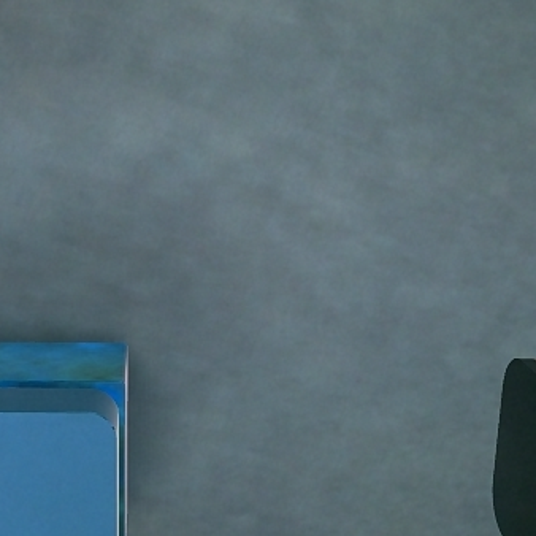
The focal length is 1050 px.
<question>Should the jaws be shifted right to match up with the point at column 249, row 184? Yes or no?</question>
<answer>Yes</answer>
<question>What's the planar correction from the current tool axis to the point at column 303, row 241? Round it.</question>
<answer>The gripper should go 2 inches right and 1 inch down.</answer>
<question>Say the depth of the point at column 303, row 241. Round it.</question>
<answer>13 inches or so.</answer>
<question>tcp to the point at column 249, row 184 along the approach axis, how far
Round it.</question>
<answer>Looks like 8 inches.</answer>
